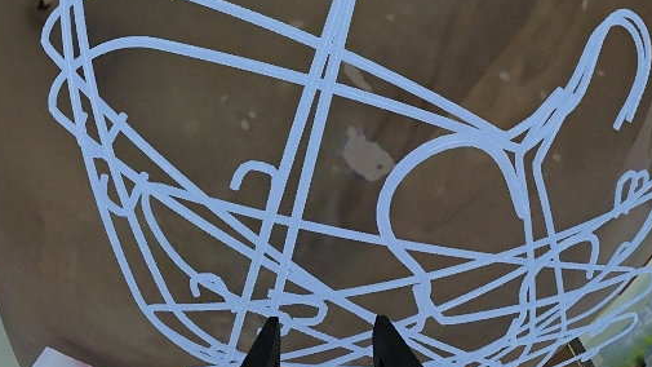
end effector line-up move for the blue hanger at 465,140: right by 4 cm, then up by 6 cm
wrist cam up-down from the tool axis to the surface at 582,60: up by 9 cm
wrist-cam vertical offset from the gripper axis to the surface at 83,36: up by 10 cm
